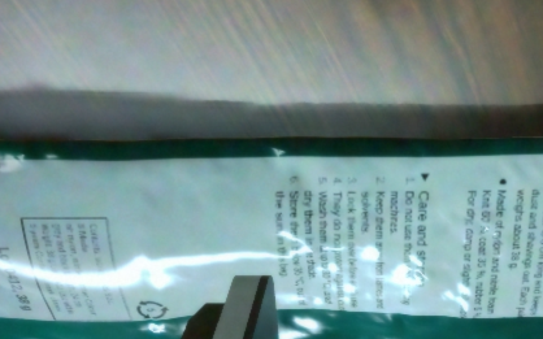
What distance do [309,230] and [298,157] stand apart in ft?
0.061

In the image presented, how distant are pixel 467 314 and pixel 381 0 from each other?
3.43 inches

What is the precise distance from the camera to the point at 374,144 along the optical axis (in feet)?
0.578

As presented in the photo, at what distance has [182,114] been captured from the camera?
18.9 cm

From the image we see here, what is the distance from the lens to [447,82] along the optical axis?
17.1 cm

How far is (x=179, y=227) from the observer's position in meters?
0.186

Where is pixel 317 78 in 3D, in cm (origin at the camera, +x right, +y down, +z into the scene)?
(1.1, -2.2, 17.6)

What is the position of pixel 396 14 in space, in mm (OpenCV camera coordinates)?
(28, -35, 163)

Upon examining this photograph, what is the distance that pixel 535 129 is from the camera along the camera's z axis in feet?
0.576

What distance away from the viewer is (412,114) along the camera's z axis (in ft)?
0.586

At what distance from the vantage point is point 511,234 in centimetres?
17.6

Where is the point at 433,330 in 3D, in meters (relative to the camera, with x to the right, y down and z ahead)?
(0.045, 0.045, 0.200)

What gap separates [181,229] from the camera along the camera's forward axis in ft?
0.611

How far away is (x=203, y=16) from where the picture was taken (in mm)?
171
